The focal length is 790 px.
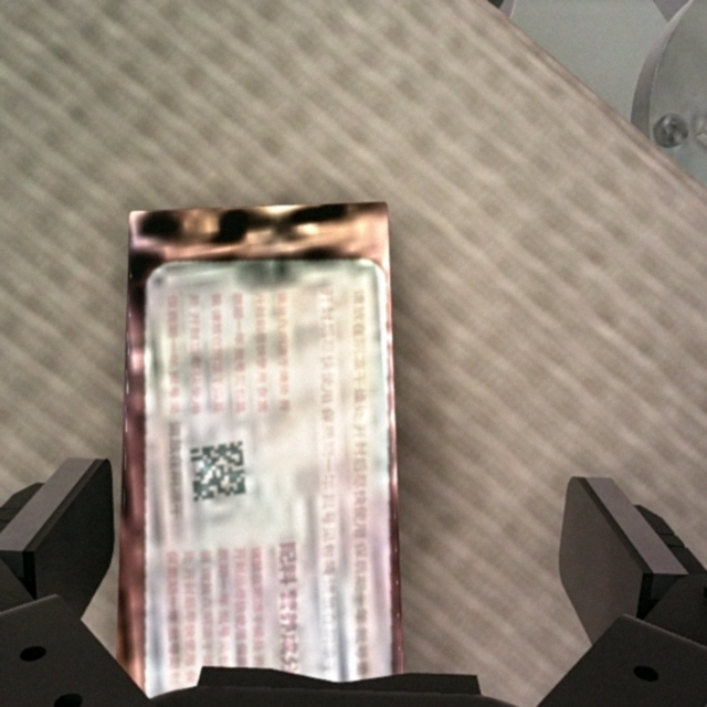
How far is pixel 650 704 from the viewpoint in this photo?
7.5 cm

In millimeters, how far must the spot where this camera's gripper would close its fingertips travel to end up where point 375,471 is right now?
9

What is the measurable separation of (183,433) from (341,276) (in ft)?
0.144

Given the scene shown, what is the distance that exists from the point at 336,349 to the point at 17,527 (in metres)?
0.067

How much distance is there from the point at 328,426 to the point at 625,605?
0.065 m

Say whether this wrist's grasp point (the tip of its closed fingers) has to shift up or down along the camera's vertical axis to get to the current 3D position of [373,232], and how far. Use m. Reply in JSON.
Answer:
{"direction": "up", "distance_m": 0.053}

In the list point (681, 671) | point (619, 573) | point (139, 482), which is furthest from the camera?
point (139, 482)

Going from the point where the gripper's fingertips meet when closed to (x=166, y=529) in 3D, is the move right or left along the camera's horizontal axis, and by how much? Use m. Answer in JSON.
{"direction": "left", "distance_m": 0.034}

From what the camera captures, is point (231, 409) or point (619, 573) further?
point (231, 409)

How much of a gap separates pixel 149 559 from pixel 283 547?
26 millimetres

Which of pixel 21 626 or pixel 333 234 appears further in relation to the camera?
pixel 333 234

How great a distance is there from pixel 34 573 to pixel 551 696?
0.072m

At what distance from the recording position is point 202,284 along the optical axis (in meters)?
0.155

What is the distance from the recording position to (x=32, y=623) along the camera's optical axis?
0.272ft

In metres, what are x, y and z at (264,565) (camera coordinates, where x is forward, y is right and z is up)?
(0.156, -0.018, -0.042)

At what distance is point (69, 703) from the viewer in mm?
73

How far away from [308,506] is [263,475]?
11 millimetres

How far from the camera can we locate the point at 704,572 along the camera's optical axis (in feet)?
0.392

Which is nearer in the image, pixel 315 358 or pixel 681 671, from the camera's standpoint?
pixel 681 671

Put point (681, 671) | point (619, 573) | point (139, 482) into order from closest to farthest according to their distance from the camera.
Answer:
1. point (681, 671)
2. point (619, 573)
3. point (139, 482)

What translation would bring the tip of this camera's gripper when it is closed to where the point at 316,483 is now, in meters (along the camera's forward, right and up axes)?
(0.003, -0.005, 0.003)

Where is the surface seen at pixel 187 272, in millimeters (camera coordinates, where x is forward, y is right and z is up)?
(155, -33, 16)

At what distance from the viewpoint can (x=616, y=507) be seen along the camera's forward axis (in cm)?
13.1

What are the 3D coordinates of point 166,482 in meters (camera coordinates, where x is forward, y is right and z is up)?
(0.154, -0.037, -0.025)

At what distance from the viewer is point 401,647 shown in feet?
0.519

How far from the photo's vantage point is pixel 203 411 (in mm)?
155

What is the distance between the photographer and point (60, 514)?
12.0cm
